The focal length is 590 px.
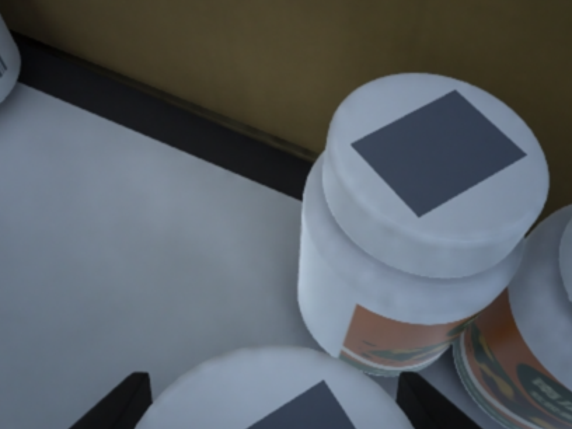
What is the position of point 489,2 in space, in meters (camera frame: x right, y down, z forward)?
(0.043, -0.045, 0.124)

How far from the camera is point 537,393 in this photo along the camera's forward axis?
0.412 feet

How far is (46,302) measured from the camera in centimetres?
17.6

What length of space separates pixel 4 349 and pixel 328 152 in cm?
12.1

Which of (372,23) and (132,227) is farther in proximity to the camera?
(132,227)

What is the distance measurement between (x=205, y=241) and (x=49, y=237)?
5.0cm

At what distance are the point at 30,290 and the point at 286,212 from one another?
8.3 cm

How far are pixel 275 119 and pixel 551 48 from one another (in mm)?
94

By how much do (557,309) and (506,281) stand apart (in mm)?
10

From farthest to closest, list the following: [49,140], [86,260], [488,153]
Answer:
[49,140], [86,260], [488,153]

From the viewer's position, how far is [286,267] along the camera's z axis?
18.4cm

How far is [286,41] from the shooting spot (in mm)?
163

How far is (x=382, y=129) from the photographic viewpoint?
10.4 centimetres

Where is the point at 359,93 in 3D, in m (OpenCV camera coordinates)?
(0.014, -0.022, 0.108)

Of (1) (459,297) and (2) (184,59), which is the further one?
(2) (184,59)

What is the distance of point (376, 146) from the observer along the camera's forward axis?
0.337 ft

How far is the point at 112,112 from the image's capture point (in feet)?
0.706

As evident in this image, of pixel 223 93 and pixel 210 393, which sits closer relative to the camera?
pixel 210 393

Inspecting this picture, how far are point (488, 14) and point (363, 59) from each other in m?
0.037

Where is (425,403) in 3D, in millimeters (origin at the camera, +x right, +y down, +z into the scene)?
(22, 29, 90)

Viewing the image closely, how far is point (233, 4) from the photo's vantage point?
0.525ft

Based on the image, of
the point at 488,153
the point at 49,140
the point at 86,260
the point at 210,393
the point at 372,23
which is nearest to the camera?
the point at 210,393

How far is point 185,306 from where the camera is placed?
0.177 metres
